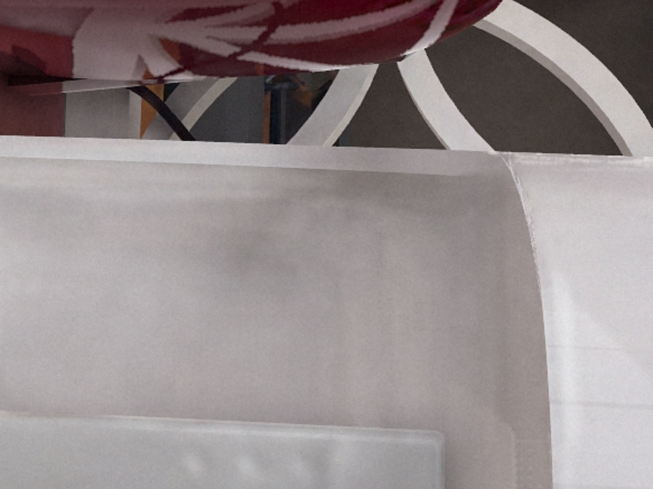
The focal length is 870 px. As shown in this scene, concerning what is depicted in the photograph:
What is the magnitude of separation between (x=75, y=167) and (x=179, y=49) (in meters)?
0.141

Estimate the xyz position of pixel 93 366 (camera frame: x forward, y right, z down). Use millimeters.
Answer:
(226, -61, 32)

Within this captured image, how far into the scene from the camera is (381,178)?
0.187 m

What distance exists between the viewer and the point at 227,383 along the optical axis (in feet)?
0.710

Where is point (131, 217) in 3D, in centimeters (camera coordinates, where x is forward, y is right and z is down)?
(22.0, -5.0, -0.7)

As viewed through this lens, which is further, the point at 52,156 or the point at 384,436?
the point at 52,156

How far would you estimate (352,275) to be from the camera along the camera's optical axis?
20.4 cm

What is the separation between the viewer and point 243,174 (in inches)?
8.06

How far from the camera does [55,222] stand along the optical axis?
8.90 inches

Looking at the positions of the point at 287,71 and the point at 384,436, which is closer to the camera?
the point at 384,436

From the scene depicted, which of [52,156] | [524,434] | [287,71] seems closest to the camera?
[524,434]

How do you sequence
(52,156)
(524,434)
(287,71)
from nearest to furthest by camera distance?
(524,434)
(52,156)
(287,71)

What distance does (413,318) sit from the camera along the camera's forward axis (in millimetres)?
191

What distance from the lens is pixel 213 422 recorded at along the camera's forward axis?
166 mm

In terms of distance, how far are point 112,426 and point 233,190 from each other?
67mm

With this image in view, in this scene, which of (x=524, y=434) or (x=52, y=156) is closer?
(x=524, y=434)

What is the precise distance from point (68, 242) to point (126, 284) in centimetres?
1.9

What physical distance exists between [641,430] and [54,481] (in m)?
0.109

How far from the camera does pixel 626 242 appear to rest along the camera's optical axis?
5.36 inches

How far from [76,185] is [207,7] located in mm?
103

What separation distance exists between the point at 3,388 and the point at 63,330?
2.4 centimetres

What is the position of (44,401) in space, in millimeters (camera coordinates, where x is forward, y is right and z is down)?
(229, -75, 42)

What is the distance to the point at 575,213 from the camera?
0.141m
